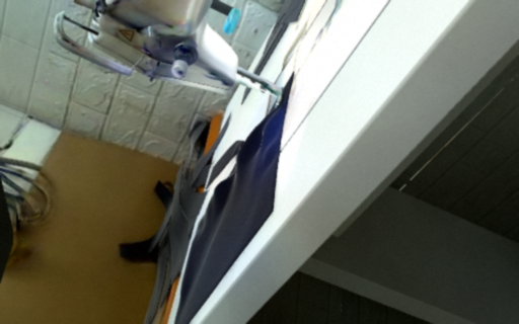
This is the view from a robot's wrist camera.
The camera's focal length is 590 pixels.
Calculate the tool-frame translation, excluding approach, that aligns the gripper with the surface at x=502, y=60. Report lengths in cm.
Go 18.5 cm to the right and 10.0 cm down.

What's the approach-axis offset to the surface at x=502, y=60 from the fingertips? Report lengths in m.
0.378 m along the approach axis.

